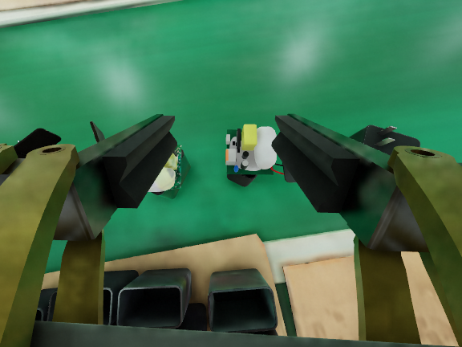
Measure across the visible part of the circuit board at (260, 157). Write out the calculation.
Actual size ~ 4.7 cm
Edges: (258, 174), (265, 127)
Apparent size = sqrt((265 - 258)**2 + (174 - 127)**2) = 48 px
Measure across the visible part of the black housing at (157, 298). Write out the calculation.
Actual size ~ 6.3 cm
Edges: (117, 298), (189, 298)
Apparent size = 189 - 117 = 72 px
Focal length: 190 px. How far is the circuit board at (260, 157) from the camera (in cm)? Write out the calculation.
Distance = focal length * actual size / apparent size = 190 * 4.7 / 48 = 18.6 cm
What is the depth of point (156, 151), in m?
0.095
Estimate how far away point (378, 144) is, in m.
0.187
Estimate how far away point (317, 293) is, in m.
0.194
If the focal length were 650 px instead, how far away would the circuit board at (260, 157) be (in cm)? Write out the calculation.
Distance = focal length * actual size / apparent size = 650 * 4.7 / 48 = 63.6 cm
